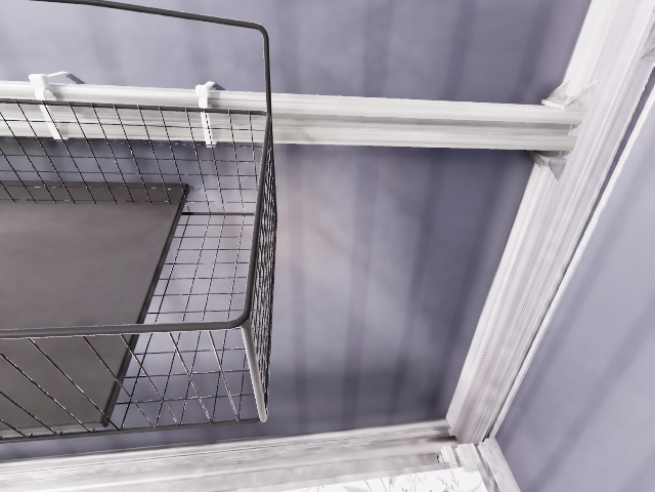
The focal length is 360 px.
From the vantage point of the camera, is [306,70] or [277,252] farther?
[277,252]

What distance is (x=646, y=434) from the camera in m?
0.241

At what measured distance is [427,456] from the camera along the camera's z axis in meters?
0.452

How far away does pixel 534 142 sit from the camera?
25.1 centimetres

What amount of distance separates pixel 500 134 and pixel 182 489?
49.6 centimetres

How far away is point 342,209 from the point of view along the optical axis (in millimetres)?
302

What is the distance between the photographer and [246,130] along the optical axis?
0.235 m

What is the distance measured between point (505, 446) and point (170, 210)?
0.454 m

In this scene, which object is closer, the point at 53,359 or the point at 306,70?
the point at 53,359

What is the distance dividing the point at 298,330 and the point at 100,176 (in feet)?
0.715

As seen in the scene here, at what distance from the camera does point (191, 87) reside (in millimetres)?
245

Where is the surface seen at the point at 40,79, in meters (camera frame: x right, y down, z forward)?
(-0.159, -0.093, 0.210)

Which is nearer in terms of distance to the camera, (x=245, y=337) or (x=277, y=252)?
(x=245, y=337)

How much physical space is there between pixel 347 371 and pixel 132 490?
0.920 ft

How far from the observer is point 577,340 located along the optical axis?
30.4 cm

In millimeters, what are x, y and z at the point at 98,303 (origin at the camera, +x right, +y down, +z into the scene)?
(-121, 31, 199)

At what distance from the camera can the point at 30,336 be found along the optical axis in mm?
106
